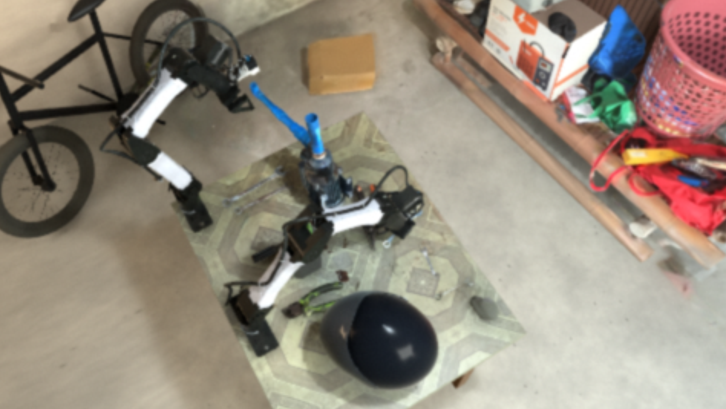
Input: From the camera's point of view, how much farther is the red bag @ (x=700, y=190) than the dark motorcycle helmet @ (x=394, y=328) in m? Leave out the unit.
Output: 0.84
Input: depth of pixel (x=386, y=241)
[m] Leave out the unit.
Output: 1.75
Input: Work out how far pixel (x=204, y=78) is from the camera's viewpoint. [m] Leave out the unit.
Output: 1.48
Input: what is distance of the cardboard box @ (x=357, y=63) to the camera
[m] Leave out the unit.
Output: 3.13
